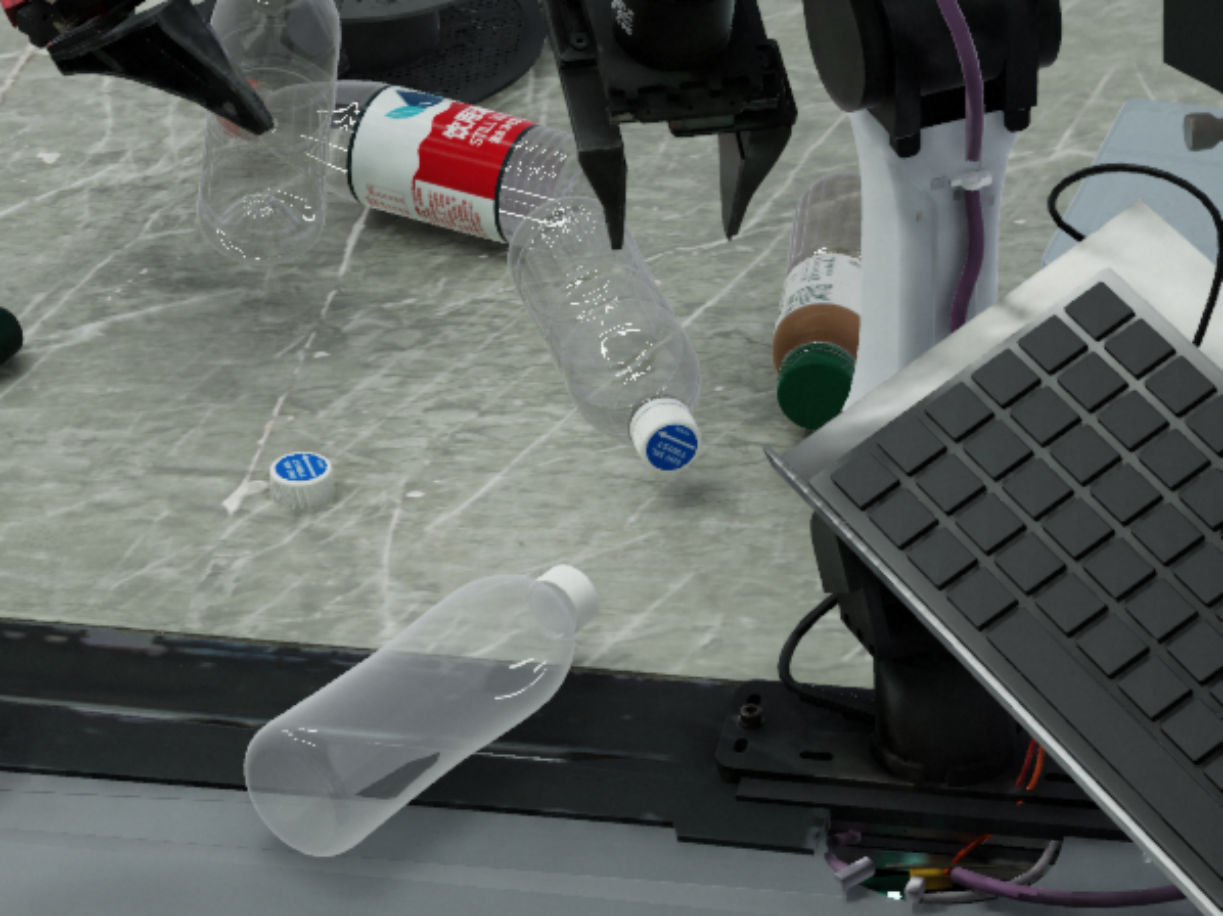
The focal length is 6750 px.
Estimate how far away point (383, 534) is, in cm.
321.3
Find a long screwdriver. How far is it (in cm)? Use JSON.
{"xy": [1, 340], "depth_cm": 335.7}
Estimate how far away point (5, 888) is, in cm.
297.9
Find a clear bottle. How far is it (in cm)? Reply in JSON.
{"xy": [277, 187], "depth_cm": 330.6}
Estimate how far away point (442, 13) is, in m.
3.67
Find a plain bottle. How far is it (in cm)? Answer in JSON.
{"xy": [500, 665], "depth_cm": 301.5}
